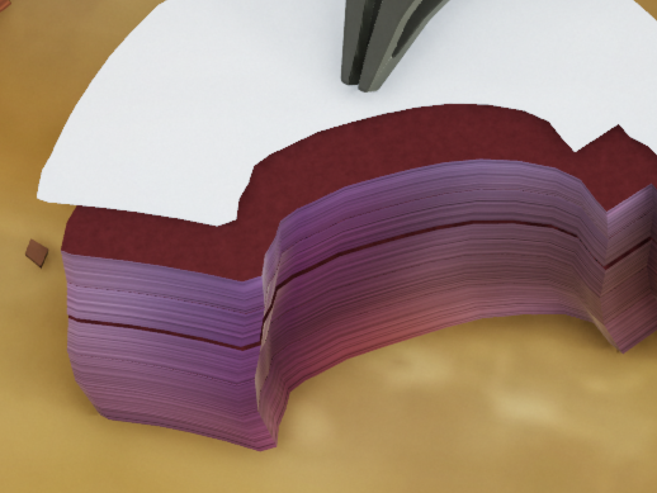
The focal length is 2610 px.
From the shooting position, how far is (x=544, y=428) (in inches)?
38.59

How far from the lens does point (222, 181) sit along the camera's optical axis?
914mm

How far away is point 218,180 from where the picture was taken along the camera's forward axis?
915mm

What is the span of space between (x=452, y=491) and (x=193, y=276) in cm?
14.0

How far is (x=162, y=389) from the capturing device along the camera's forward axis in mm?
958

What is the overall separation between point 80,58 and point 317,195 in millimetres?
197

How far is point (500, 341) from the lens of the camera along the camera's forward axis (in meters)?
1.000

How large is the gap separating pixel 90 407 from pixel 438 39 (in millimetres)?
193

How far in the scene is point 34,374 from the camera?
99.7 centimetres

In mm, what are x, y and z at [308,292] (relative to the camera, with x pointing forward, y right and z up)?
(954, -7, -17)

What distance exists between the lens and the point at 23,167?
1.046m

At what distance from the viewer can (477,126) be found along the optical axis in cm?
92.9

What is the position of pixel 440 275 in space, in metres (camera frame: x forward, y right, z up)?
(0.976, 0.042, -0.011)

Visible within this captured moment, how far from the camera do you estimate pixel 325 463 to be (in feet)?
3.198

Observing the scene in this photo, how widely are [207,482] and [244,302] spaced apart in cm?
9.7

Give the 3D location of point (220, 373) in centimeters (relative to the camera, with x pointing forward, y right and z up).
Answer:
(94.0, -3.9, -4.6)
